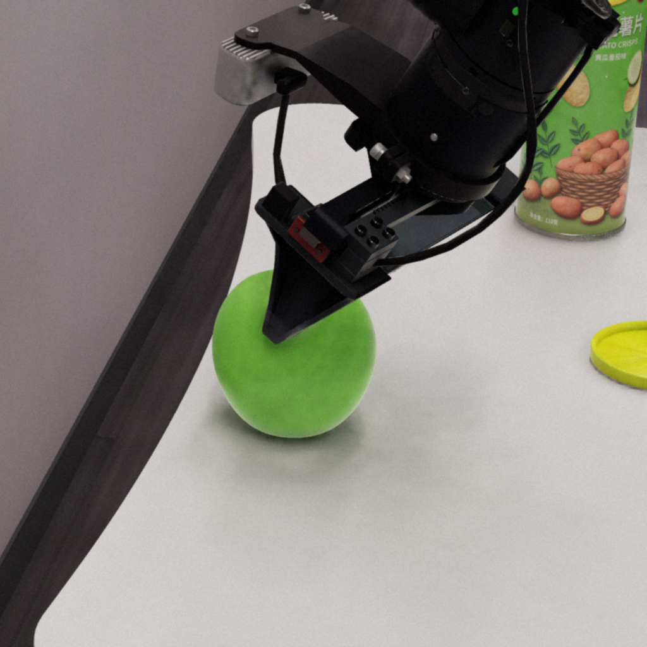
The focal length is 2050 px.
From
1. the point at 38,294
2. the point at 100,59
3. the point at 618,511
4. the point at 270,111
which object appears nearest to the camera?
the point at 618,511

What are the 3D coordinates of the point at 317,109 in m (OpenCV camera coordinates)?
(-0.004, -0.148, 1.420)

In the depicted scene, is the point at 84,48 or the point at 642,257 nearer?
the point at 642,257

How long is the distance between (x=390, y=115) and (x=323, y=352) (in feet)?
0.404

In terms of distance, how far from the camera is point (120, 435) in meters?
2.366

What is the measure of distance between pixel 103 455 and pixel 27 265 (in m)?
0.381

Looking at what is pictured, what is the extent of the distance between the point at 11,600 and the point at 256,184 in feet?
2.893

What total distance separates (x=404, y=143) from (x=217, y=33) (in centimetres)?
207.4

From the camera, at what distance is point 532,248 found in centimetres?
121.1

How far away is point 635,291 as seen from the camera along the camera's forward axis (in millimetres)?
1160

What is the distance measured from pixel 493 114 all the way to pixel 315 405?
0.579ft

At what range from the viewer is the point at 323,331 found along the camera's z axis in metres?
0.948

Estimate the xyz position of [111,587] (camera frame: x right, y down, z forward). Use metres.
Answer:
(-0.089, 0.111, 0.858)

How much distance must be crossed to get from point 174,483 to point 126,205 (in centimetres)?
151.5

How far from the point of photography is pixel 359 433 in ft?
3.252

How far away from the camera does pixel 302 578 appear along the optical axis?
0.871 metres

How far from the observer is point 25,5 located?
190.4 cm

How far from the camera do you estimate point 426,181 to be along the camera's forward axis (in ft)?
2.890

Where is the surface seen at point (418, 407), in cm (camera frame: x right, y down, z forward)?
(4.7, 4.2, 101.9)

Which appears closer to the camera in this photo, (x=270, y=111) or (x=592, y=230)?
(x=592, y=230)

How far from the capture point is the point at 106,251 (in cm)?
234.6

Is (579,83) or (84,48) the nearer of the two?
(579,83)

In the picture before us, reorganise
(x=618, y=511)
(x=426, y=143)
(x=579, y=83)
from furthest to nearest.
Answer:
1. (x=579, y=83)
2. (x=618, y=511)
3. (x=426, y=143)
